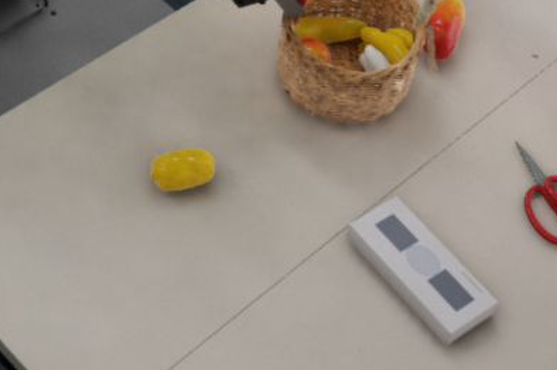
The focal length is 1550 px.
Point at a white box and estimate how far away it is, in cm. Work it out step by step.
Location: (447, 295)
Endpoints: (367, 213), (474, 326)
Apparent span = √((474 − 367)² + (326 − 213)²) = 156 px
Physical span ≈ 19.1 cm
Depth = focal length × physical span / apparent span = 1550 × 19.1 / 156 = 189.8 cm
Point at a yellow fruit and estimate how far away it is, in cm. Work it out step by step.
Location: (191, 160)
Endpoints: (149, 175), (214, 162)
Apparent span = √((214 − 149)² + (175 − 162)²) = 66 px
Physical span ≈ 8.2 cm
Depth = focal length × physical span / apparent span = 1550 × 8.2 / 66 = 192.6 cm
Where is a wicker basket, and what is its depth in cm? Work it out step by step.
Location: (324, 95)
Endpoints: (281, 25), (433, 35)
Apparent span = √((433 − 281)² + (35 − 25)²) = 152 px
Physical span ≈ 20.5 cm
Depth = focal length × physical span / apparent span = 1550 × 20.5 / 152 = 209.0 cm
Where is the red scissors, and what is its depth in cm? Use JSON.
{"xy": [542, 188], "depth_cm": 200.2}
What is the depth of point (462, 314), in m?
1.841
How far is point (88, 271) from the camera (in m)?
1.858
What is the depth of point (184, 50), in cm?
209.9
